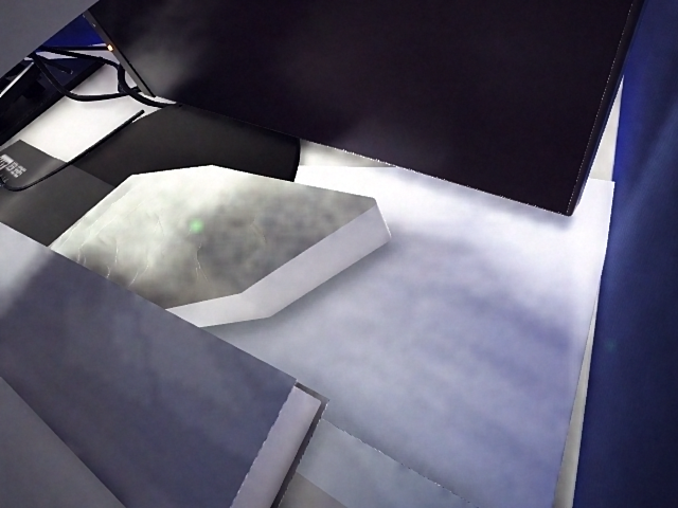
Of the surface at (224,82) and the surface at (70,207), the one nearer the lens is the surface at (224,82).
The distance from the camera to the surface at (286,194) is 6in.
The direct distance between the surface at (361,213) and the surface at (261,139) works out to 5in.
